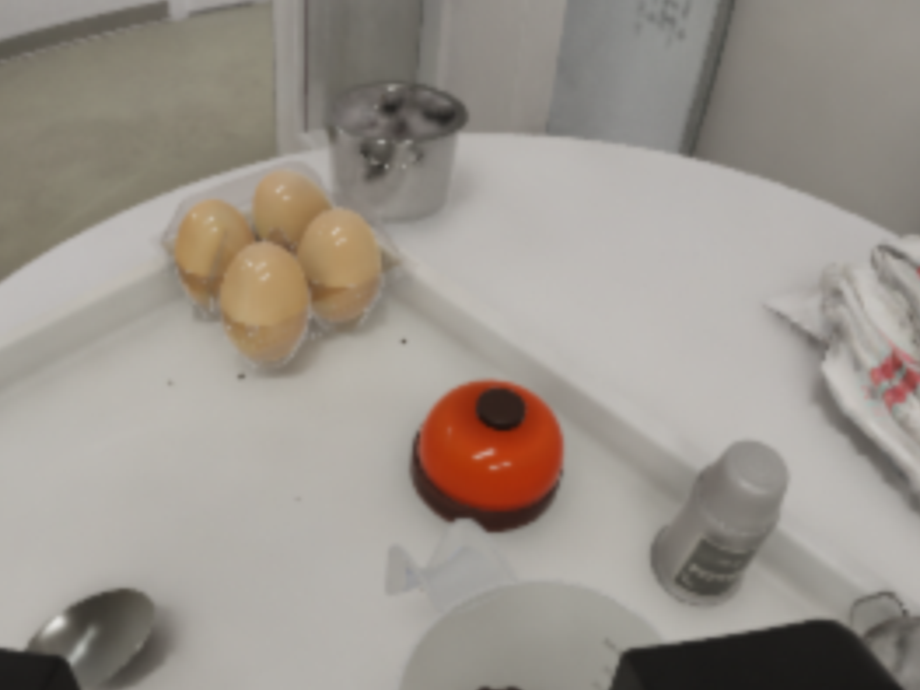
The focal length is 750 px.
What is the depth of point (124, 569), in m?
0.294
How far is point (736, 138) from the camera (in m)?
0.868
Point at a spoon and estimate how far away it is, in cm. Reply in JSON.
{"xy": [96, 632], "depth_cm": 26.3}
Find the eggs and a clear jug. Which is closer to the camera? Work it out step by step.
Eggs: pixel (295, 232), depth ≈ 35.6 cm
Clear jug: pixel (480, 625), depth ≈ 21.6 cm
Depths: 21.6 < 35.6
Answer: clear jug
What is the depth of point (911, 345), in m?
0.337
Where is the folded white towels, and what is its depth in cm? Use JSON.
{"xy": [862, 323], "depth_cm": 35.6}
